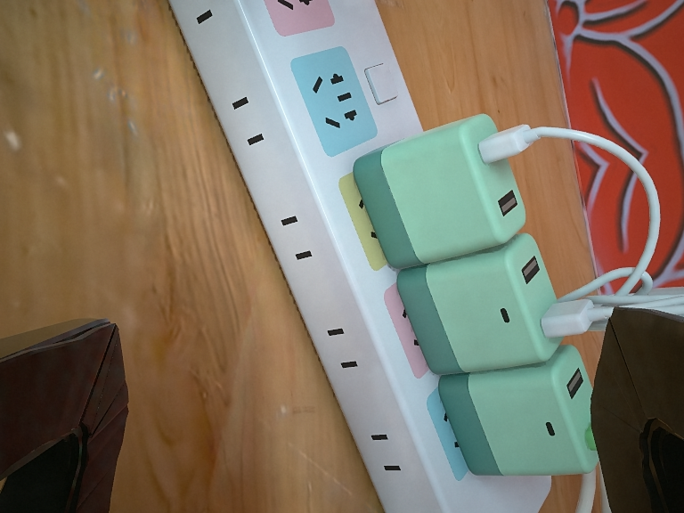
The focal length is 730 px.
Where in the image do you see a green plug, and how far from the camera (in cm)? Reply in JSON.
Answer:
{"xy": [476, 184], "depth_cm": 22.6}

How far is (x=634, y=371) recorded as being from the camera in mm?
76

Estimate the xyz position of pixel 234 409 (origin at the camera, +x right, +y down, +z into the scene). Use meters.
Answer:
(-0.034, 0.049, 0.233)

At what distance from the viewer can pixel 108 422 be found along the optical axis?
0.081 metres

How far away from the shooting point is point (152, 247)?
8.71 inches

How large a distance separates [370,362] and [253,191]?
0.071 meters

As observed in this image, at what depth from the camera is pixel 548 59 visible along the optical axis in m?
0.498

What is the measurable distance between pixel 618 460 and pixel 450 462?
0.192 meters

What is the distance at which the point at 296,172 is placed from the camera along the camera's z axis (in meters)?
0.237

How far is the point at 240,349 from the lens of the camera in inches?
9.43

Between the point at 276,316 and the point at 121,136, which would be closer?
the point at 121,136

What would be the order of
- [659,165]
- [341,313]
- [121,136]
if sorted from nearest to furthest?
[121,136]
[341,313]
[659,165]

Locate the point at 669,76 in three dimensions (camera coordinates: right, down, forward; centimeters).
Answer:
(22.0, -12.1, 49.2)

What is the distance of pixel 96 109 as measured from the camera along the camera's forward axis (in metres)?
0.216

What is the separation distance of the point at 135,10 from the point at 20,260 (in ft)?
0.305

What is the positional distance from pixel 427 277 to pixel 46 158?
0.125 m

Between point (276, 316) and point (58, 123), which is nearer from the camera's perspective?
point (58, 123)

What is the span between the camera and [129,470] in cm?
20.1
